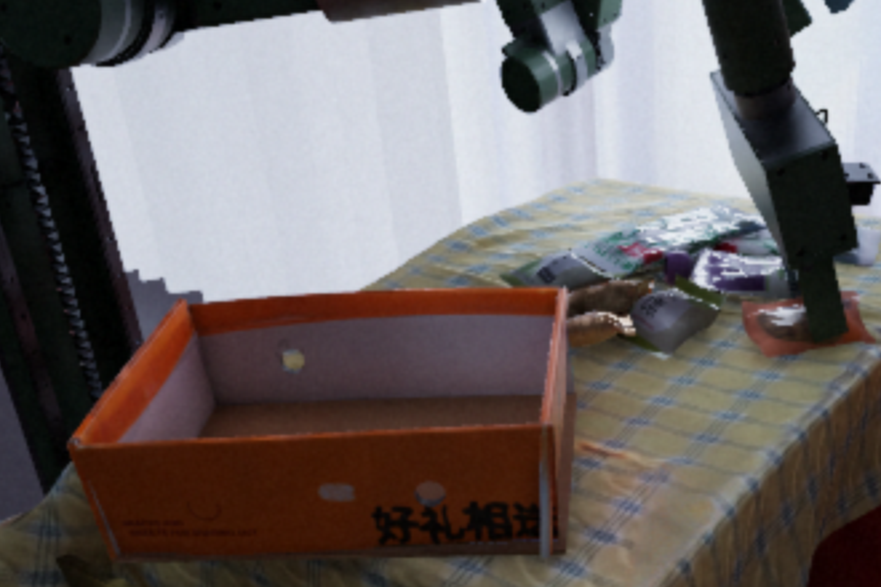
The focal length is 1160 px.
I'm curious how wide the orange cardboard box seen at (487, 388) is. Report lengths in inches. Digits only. 11.3
